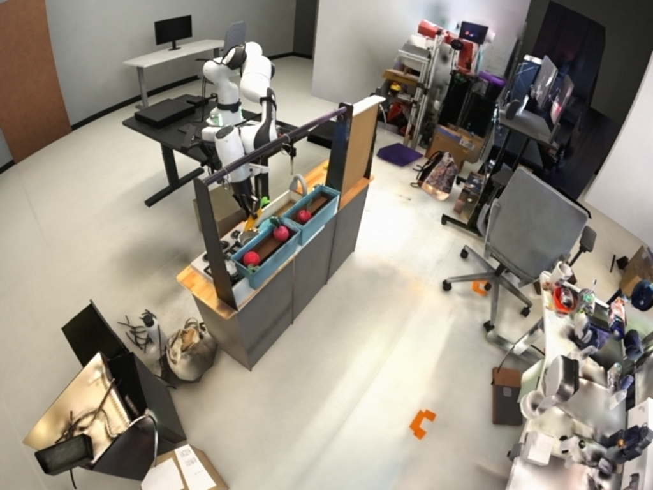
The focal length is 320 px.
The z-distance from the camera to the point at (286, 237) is 1.1m.
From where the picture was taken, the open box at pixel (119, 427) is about 0.7m away.
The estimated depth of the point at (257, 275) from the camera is 1.0m.
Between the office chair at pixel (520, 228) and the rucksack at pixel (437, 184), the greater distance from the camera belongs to the rucksack.
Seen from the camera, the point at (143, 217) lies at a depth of 2.1m.
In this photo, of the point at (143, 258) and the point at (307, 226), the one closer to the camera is the point at (307, 226).
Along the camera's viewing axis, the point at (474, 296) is 1.9m out.
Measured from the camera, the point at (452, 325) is 1.7m away.
